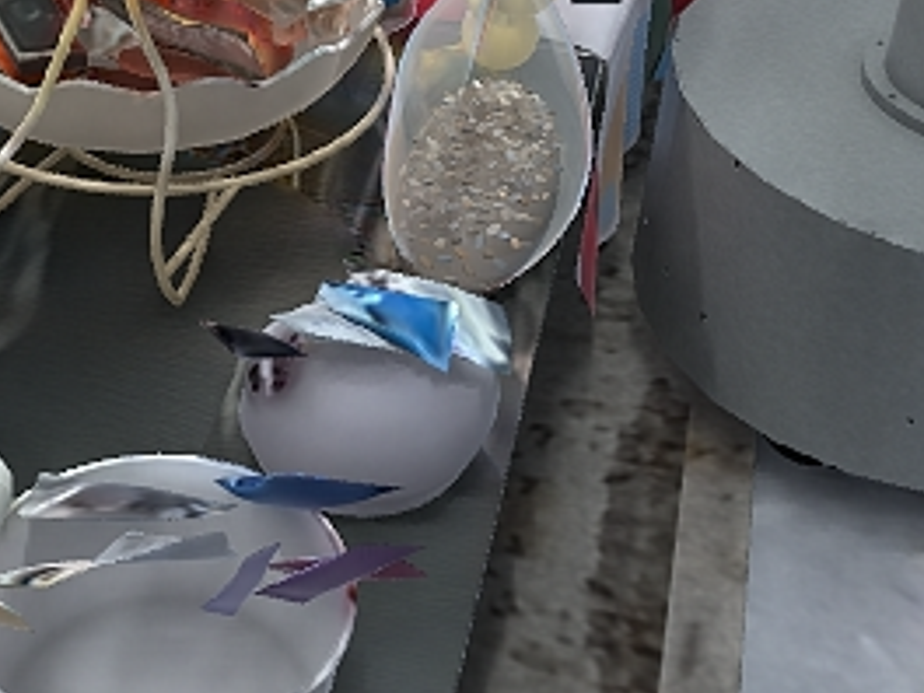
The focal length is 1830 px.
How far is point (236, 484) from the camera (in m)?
0.738
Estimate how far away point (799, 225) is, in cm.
137.1
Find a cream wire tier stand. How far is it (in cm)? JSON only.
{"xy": [169, 131], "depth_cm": 90.2}
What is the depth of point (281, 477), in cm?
69.7
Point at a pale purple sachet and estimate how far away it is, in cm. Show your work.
Position in the image: (243, 582)
Opposite edges: (227, 583), (412, 555)
Size in the image = sqrt((412 - 227)^2 + (583 - 555)^2) = 187 px
Actual size ≈ 7.0 cm
Distance = focal length * actual size / size in the image = 1830 * 7.0 / 187 = 68.5 cm
